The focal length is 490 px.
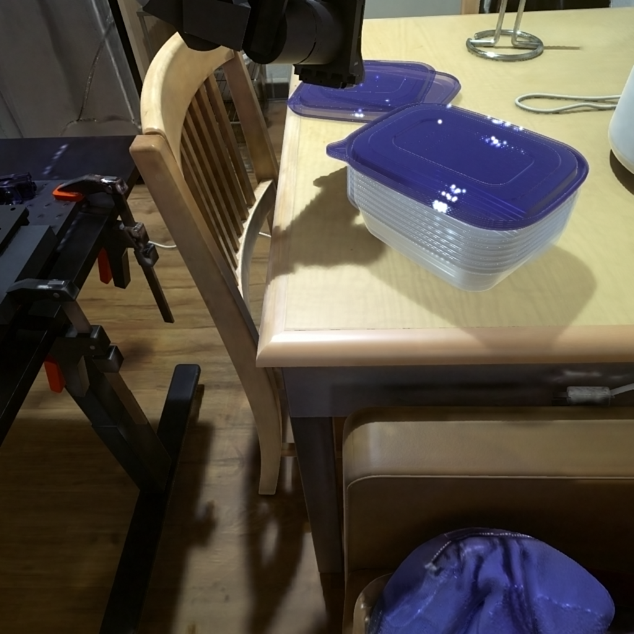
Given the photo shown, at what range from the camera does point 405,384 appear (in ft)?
1.66

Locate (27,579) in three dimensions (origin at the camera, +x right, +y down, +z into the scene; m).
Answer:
(-0.621, 0.562, 1.049)

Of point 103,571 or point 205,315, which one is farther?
point 205,315

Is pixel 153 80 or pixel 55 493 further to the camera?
pixel 55 493

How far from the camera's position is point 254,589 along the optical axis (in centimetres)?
101.4

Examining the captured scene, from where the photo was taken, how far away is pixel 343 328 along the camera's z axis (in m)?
0.46

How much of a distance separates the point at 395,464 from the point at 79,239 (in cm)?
48.1

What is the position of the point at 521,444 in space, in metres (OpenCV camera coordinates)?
(0.188, 0.117, 0.451)

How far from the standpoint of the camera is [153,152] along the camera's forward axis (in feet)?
1.67

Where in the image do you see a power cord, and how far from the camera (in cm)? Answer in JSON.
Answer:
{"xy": [589, 392], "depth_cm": 47.4}

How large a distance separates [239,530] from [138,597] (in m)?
0.24

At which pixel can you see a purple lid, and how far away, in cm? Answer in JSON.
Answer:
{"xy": [496, 150], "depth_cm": 45.1}

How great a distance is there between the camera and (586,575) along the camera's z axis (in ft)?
1.45

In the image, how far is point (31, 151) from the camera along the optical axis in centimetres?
79.4

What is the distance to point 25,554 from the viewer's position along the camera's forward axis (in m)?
1.08

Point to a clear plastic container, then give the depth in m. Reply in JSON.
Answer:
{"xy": [450, 267], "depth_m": 0.455}

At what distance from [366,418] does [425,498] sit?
0.09 m

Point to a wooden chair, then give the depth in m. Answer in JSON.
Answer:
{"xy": [188, 138], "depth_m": 0.681}

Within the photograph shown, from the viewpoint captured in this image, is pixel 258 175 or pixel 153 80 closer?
pixel 153 80

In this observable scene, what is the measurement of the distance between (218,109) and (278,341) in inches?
21.04

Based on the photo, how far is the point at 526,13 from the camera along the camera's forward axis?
1.01 meters
